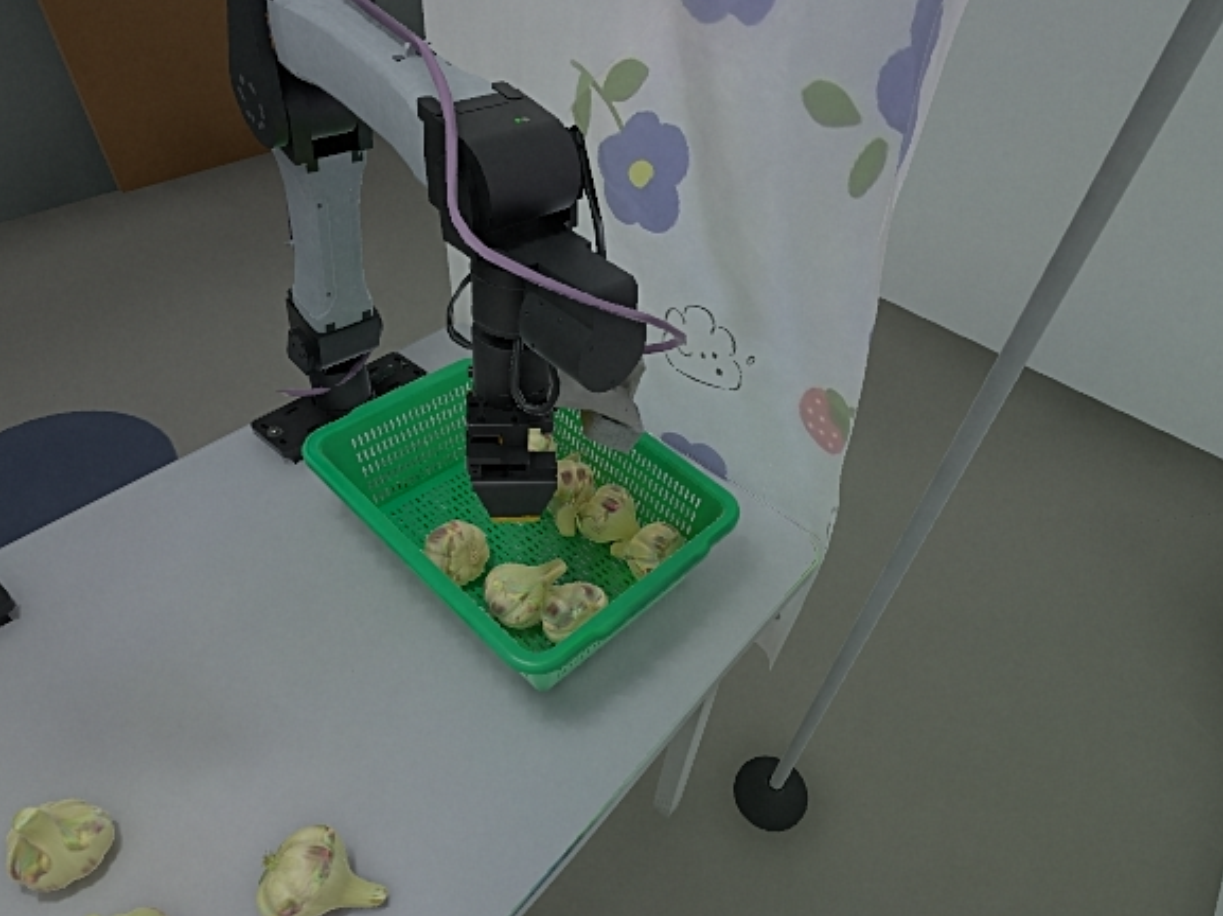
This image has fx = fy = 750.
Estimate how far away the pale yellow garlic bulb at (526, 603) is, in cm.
69.0
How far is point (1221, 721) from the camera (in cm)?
161.6
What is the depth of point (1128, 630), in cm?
175.8
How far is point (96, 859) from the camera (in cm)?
53.0
